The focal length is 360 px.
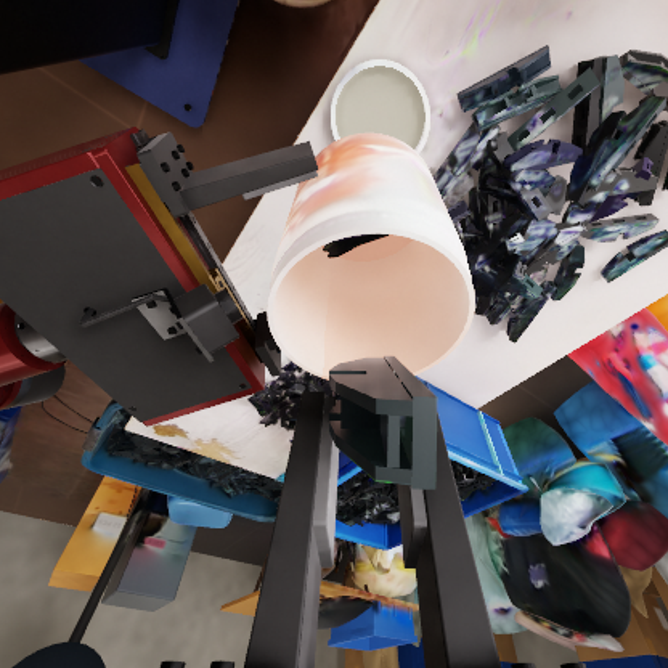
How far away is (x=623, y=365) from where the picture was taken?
91.7 centimetres

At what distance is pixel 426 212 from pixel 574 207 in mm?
275

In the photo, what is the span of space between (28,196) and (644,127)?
410 mm

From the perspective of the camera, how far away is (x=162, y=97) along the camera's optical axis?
0.966m

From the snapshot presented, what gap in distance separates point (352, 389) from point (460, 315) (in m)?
0.097

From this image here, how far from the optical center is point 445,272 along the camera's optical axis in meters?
0.179

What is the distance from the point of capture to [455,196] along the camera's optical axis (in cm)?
35.5

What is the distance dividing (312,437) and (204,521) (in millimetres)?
1958

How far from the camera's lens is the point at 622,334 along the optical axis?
91.5 cm

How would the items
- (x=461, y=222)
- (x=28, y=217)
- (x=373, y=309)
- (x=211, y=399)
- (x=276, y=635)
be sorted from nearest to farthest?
(x=276, y=635), (x=28, y=217), (x=373, y=309), (x=211, y=399), (x=461, y=222)

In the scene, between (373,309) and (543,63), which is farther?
(543,63)

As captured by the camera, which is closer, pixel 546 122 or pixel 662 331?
pixel 546 122

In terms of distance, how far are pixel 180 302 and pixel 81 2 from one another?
2.324ft

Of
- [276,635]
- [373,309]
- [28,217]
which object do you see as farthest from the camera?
[373,309]

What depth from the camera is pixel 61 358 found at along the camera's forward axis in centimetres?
21.4

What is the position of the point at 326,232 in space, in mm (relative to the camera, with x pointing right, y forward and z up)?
(-2, 124, 35)

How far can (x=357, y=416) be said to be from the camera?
0.080 m

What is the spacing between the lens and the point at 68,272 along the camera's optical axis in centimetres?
17.6

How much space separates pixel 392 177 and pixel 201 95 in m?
1.034

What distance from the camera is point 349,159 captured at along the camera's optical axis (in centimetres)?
16.7

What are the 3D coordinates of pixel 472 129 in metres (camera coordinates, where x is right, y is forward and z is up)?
(0.125, 0.316, 0.182)

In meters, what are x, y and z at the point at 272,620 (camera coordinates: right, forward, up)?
(-0.011, 0.064, -0.051)
